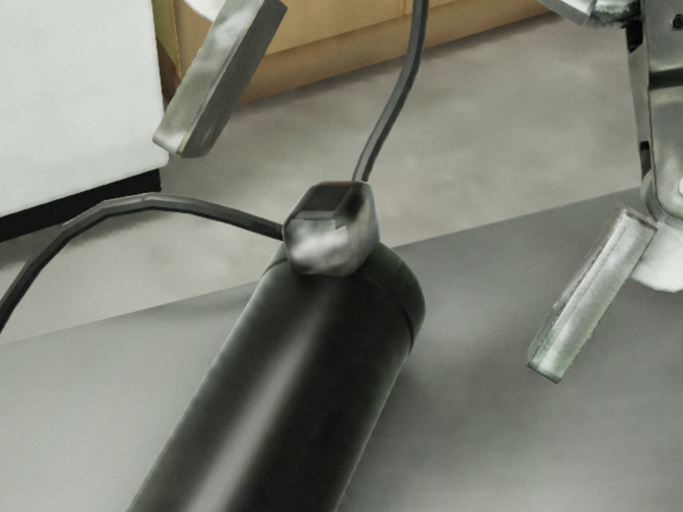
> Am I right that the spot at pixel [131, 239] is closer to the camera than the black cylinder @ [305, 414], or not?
No.
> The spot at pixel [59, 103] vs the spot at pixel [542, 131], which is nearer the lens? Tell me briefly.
the spot at pixel [59, 103]
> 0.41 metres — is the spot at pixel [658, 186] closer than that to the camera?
Yes.
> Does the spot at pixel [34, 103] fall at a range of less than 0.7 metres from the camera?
No.
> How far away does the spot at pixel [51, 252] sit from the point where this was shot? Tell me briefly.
Somewhere near 0.30 metres.
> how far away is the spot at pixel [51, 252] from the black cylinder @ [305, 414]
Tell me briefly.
Just about 0.10 metres.
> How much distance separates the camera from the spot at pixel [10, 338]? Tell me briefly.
Maybe 1.40 metres.
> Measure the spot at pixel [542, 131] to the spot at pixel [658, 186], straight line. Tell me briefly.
Somewhere around 1.48 metres.
